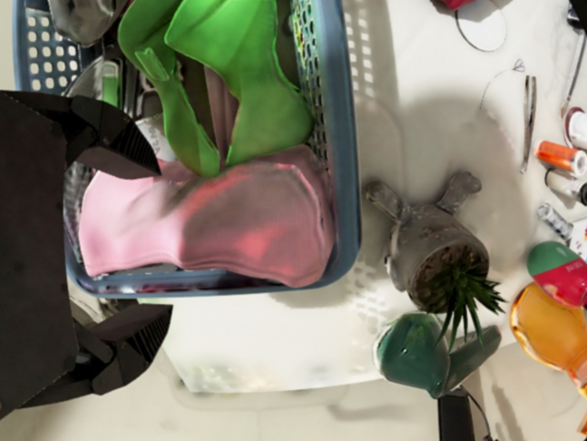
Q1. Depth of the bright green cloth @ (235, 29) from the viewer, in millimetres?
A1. I'd estimate 126mm.

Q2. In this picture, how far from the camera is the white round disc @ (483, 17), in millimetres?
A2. Roughly 168mm from the viewpoint.

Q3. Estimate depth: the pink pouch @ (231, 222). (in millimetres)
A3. That's 158mm.

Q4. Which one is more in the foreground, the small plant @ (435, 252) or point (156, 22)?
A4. I'd say point (156, 22).

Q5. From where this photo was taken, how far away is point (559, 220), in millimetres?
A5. Depth: 213mm.

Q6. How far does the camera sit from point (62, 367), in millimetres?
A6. The depth is 61mm.

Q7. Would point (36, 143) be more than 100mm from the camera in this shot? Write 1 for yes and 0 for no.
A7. 0

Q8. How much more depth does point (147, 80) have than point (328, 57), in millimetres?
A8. Estimated 58mm.

